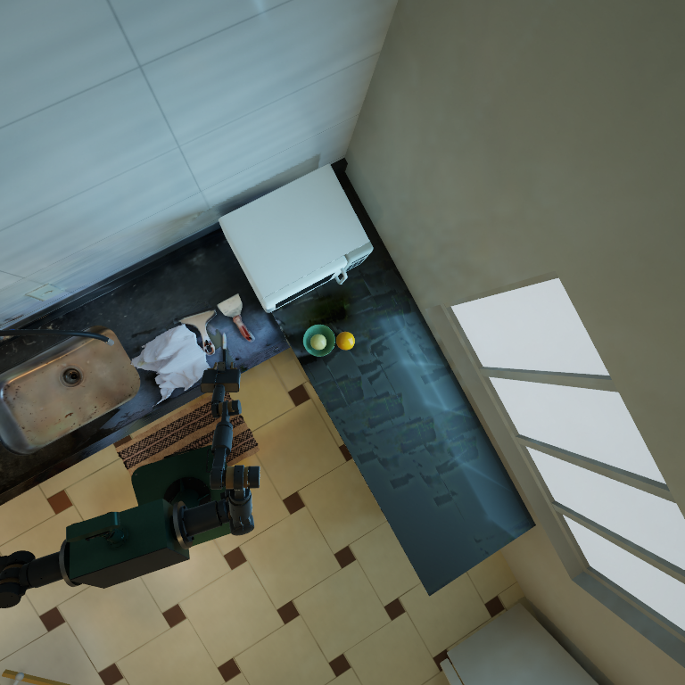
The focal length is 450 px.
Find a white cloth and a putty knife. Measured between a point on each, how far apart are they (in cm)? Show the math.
White cloth: pixel (158, 356), depth ≈ 178.0 cm
Putty knife: pixel (231, 303), depth ≈ 188.7 cm
Gap across the image ≈ 33.9 cm
Depth gap = 188.7 - 178.0 = 10.7 cm
Distance = √(gap across the image² + depth gap²) = √(33.9² + 10.7²) = 35.5 cm
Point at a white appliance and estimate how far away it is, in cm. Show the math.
Position in the image: (277, 266)
Opposite edges: (242, 269), (355, 213)
Size in pixels = √((355 - 242)² + (269 - 213)²) = 126 px
Real size ≈ 46.3 cm
Depth = focal length × real size / size in pixels = 450 × 46.3 / 126 = 165.4 cm
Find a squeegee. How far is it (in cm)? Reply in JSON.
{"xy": [192, 320], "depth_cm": 185.4}
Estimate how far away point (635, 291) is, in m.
0.834
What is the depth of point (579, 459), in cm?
151.1
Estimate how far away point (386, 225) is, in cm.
182.1
